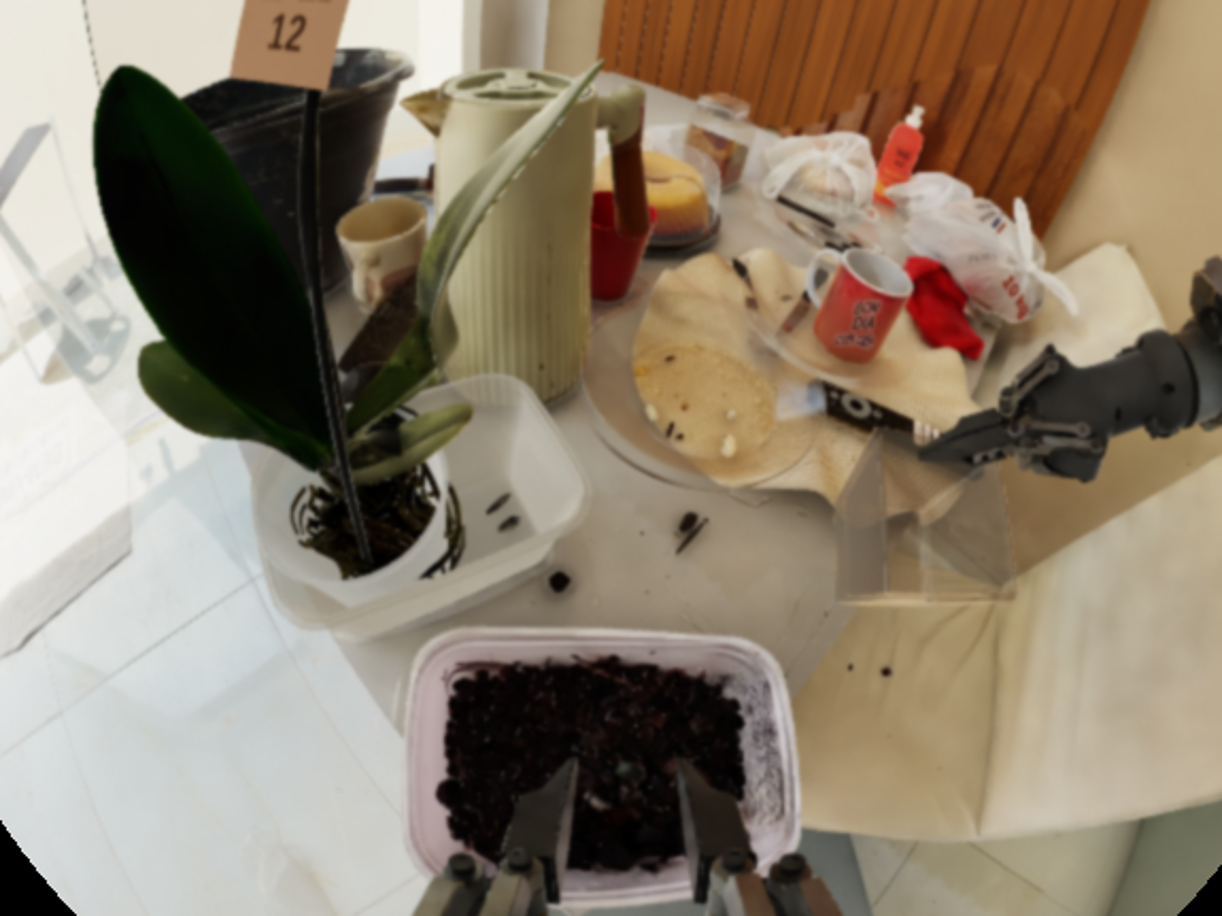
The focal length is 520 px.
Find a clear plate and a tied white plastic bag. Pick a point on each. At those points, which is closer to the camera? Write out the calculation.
Clear plate: pixel (785, 404), depth: about 46.9 cm
Tied white plastic bag: pixel (999, 277), depth: about 57.1 cm
Depths: 46.9 < 57.1
Closer to the camera: clear plate
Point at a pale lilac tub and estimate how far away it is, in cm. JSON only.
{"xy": [772, 744], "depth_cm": 23.5}
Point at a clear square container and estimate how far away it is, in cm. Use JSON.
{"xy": [934, 532], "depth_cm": 32.5}
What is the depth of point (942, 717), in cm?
56.7
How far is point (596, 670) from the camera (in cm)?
27.8
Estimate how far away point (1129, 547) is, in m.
0.47
